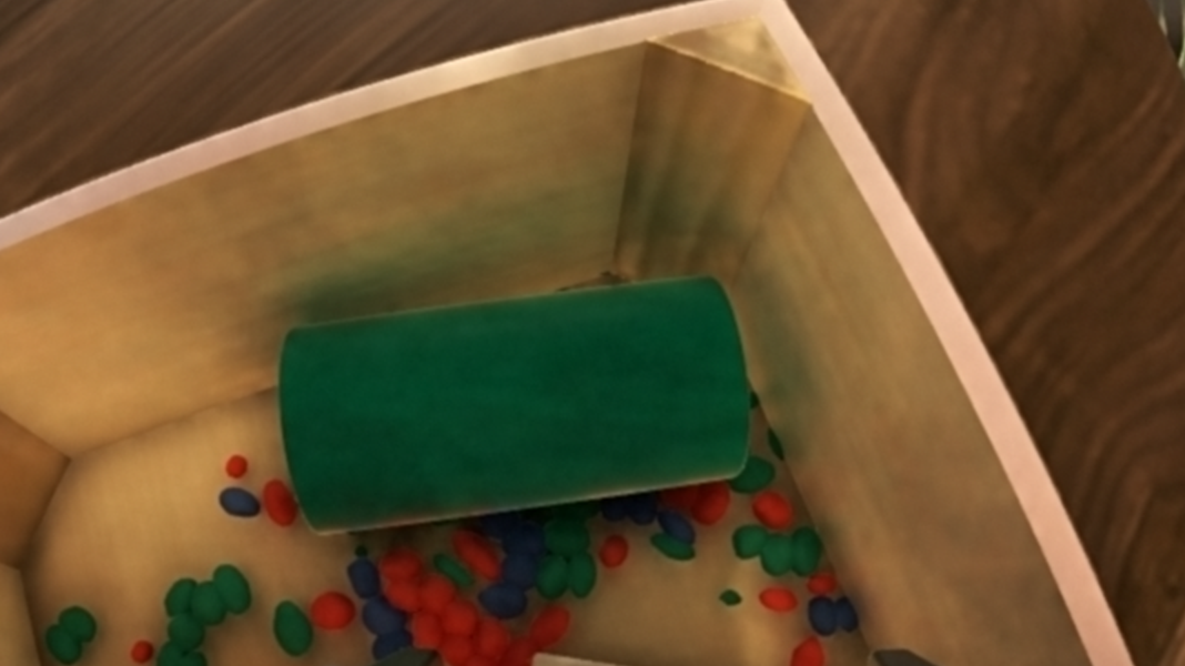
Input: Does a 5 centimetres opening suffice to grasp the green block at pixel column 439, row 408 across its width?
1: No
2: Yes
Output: 2
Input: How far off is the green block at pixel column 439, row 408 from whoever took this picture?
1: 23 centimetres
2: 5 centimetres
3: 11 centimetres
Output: 3
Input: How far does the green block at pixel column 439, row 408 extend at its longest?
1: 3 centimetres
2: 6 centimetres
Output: 2
